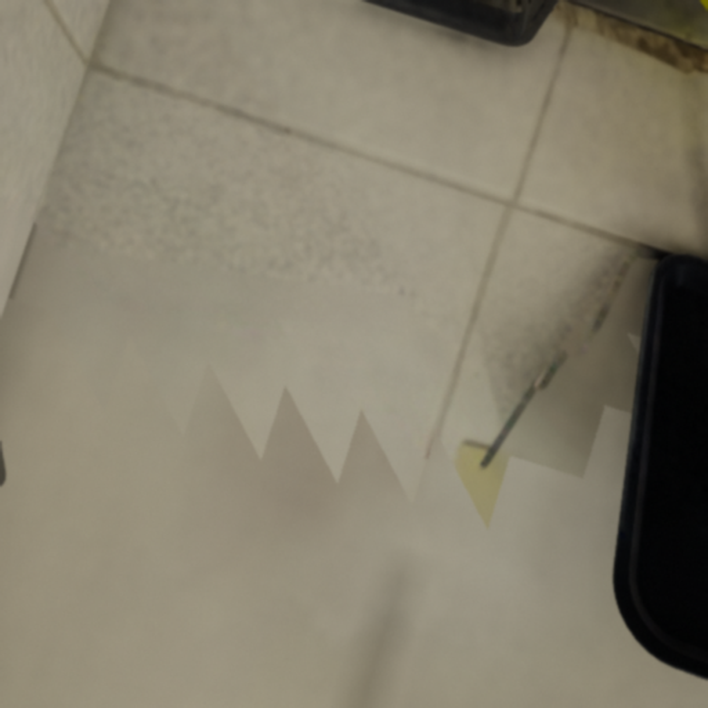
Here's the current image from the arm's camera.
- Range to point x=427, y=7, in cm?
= 65.5
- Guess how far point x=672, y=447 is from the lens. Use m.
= 0.597
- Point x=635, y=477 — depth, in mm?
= 555
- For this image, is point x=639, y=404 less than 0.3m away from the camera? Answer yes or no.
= No
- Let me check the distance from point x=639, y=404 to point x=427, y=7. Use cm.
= 37.0
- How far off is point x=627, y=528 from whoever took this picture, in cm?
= 53.4
